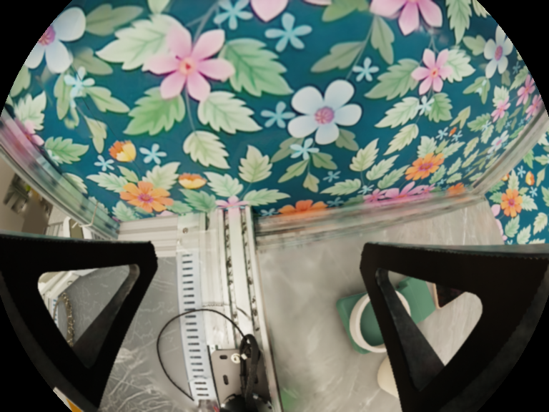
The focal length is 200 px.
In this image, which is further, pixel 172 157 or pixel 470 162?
pixel 470 162

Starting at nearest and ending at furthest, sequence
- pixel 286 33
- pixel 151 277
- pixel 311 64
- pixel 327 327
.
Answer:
pixel 151 277
pixel 286 33
pixel 311 64
pixel 327 327

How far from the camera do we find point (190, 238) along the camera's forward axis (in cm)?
30.6

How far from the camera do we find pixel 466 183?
414 millimetres

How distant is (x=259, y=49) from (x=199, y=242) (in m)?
0.279

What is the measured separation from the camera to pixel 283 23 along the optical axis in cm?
10.8

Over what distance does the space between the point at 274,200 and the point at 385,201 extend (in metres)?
0.245

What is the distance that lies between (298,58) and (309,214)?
27.5cm

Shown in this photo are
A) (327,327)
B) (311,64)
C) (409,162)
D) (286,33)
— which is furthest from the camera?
(409,162)

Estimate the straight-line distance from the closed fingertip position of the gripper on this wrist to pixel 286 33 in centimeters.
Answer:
16.4

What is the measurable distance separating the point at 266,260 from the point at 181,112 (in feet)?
0.762

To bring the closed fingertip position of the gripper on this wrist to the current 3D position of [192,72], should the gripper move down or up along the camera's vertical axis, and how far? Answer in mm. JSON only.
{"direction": "up", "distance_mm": 135}

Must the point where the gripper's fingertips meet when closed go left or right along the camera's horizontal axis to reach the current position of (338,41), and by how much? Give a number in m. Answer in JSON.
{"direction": "right", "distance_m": 0.063}

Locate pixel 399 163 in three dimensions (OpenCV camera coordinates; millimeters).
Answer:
(221, -75, 296)

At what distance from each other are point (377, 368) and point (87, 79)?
1.656ft

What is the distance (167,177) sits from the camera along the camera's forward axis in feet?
0.788

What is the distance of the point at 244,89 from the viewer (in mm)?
159

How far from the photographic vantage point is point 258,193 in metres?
0.315

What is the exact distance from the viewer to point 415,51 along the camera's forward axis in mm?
122

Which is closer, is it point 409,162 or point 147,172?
point 147,172

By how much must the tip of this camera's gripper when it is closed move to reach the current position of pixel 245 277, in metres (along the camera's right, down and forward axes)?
(-0.035, 0.086, 0.205)

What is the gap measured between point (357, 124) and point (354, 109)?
2.4 cm

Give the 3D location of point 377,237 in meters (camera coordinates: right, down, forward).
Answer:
(0.182, 0.055, 0.315)

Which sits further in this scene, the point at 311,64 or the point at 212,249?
the point at 212,249

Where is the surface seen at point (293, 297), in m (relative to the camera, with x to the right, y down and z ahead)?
(0.028, 0.134, 0.270)

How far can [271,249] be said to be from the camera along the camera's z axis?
0.305 m

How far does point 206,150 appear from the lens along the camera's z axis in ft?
0.710
